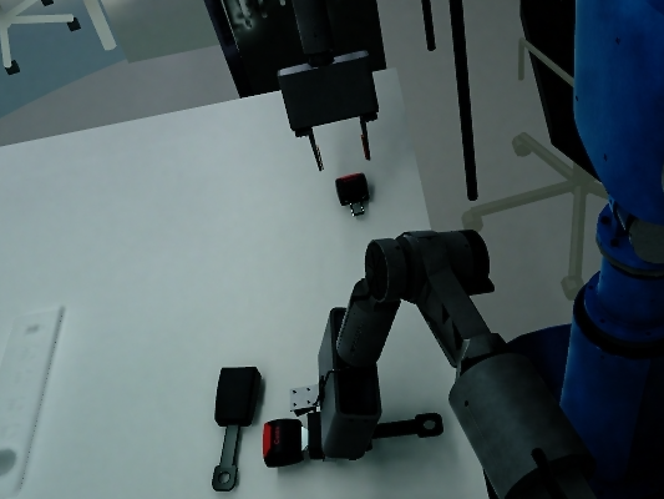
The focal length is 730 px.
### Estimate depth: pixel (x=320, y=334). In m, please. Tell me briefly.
About 1.016 meters from the camera.

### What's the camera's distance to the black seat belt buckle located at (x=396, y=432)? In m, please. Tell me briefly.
It's roughly 0.864 meters from the lens.

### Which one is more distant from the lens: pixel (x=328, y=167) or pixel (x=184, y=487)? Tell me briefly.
It's pixel (x=328, y=167).

